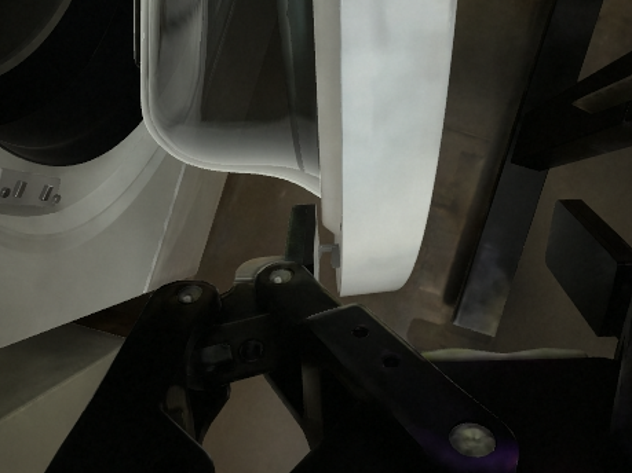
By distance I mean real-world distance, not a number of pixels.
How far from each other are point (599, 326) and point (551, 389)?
0.054 metres

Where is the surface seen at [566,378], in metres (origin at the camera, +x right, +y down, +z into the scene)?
(0.041, 0.023, 0.091)

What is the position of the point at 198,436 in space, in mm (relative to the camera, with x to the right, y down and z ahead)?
(-23, 39, 109)

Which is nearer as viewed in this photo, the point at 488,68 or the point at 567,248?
the point at 567,248

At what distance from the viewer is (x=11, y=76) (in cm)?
50.1

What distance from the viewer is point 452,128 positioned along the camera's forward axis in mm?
944

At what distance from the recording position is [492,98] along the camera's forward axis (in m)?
0.941

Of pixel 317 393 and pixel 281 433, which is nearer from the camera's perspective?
pixel 317 393

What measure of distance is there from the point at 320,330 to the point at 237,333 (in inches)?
1.02

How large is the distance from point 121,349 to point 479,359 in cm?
6.2

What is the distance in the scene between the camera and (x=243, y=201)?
95.1cm

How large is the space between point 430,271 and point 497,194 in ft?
0.561

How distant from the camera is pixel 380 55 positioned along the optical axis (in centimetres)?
19.2

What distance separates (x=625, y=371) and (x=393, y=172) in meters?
0.148

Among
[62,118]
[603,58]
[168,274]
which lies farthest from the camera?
[603,58]

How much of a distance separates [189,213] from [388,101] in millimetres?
561

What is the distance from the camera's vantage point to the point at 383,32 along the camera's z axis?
0.615ft

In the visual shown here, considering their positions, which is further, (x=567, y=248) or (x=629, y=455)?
(x=567, y=248)

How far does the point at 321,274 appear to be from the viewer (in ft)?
3.124

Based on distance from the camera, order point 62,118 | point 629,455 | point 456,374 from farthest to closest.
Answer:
point 62,118 > point 456,374 > point 629,455

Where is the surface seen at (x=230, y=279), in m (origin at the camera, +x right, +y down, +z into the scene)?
(-0.144, 0.073, 0.955)

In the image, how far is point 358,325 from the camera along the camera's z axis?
96 millimetres

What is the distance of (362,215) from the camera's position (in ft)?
0.793
